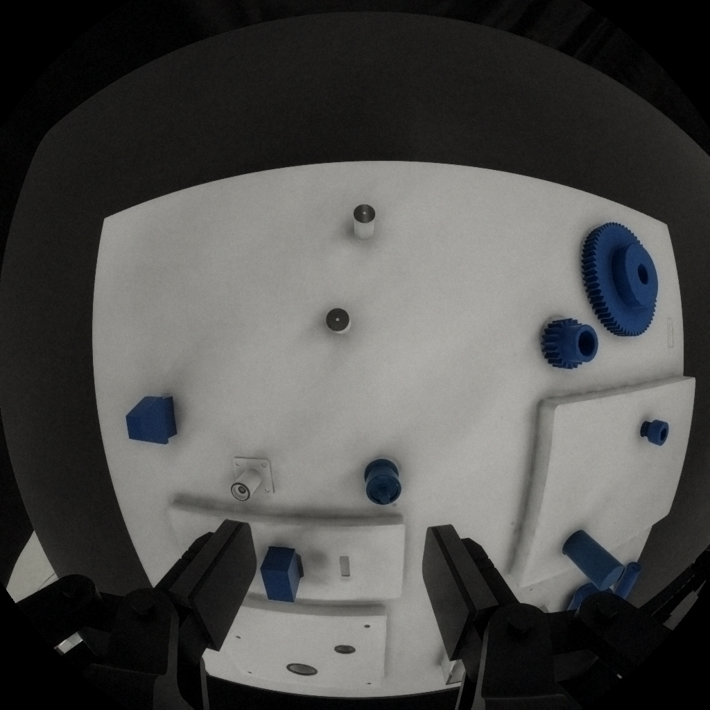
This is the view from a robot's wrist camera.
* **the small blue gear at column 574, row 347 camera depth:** 9.2 centimetres
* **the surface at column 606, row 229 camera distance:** 10.0 centimetres
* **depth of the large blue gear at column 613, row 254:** 10.1 centimetres
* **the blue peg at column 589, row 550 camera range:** 8.5 centimetres
